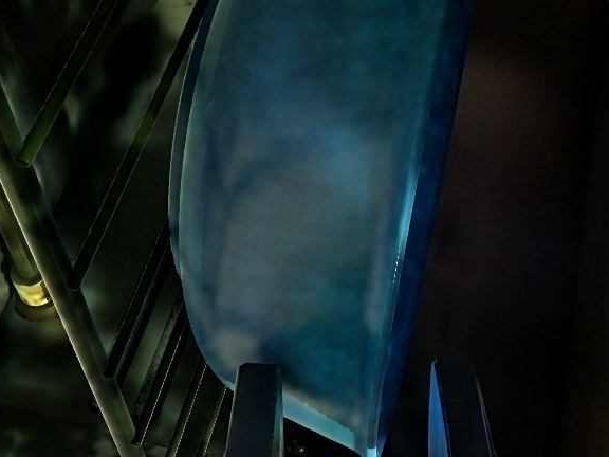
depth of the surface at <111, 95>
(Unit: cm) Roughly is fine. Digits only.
34
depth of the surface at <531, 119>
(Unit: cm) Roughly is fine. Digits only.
33
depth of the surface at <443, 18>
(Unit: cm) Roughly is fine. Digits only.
13
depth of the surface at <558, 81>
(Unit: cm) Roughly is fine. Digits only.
34
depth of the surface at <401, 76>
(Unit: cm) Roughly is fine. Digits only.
14
